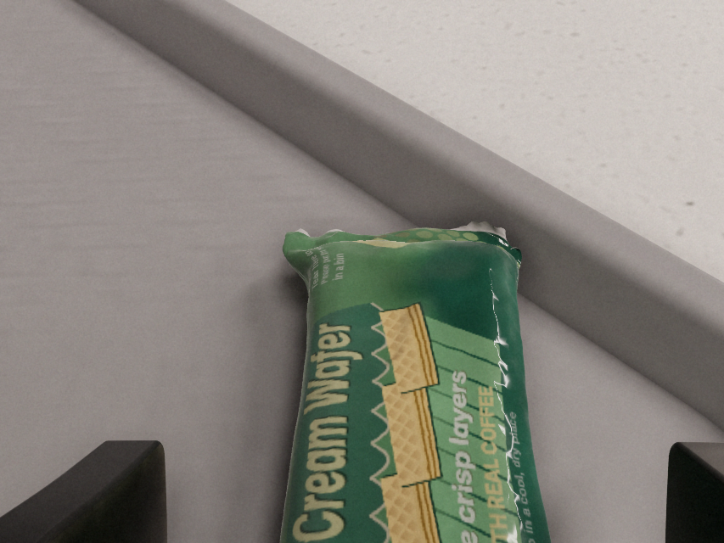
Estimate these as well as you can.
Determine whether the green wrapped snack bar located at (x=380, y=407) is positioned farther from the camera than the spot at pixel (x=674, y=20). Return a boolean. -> false
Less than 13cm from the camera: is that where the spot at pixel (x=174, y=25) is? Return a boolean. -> false
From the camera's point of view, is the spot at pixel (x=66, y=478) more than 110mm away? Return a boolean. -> false
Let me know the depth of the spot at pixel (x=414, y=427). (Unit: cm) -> About 11.1cm from the camera.
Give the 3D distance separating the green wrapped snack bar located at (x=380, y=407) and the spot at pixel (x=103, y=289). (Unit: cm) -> I'd say 8.3cm.
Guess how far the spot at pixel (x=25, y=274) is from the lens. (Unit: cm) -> Depth: 17.1cm.
